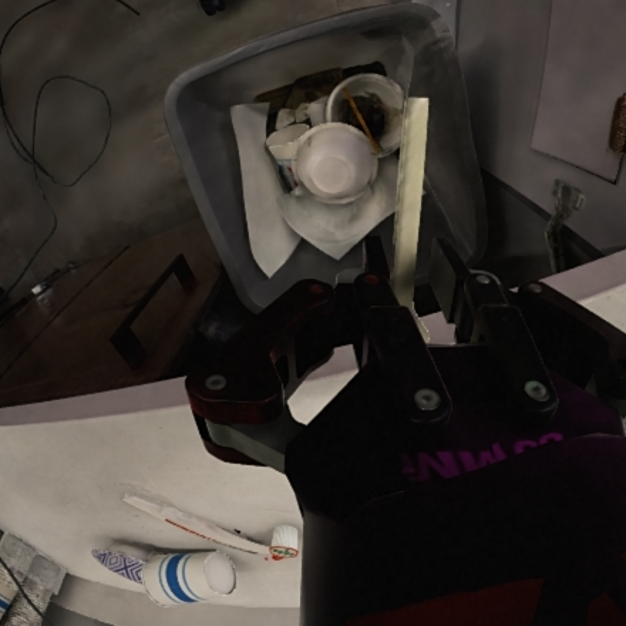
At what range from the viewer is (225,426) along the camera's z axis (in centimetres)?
8.8

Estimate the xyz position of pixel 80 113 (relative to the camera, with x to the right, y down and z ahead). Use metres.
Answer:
(-0.733, -0.589, 0.936)

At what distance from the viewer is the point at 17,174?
105.1cm

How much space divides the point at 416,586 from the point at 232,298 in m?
0.782

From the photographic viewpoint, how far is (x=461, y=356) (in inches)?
3.79

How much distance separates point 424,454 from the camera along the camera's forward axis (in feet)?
0.237

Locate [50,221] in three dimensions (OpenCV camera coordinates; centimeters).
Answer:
(-94.6, -29.8, 114.5)

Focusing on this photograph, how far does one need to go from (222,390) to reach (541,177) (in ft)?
1.471

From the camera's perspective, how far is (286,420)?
89mm

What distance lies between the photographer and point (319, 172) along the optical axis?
1.982 feet

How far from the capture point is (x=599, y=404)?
77mm

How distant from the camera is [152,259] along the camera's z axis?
2.624 ft

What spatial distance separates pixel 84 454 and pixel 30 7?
1346 millimetres

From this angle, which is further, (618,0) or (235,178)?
(235,178)

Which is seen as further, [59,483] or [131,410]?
[59,483]

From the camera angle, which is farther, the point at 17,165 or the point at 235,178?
the point at 17,165

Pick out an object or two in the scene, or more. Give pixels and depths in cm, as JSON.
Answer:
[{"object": "open cabinet door", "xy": [547, 118], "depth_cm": 34.1}, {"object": "patterned paper bowl", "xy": [127, 568], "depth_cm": 51.6}, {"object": "patterned paper cup", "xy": [209, 579], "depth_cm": 40.7}]

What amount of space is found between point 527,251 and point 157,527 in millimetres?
637
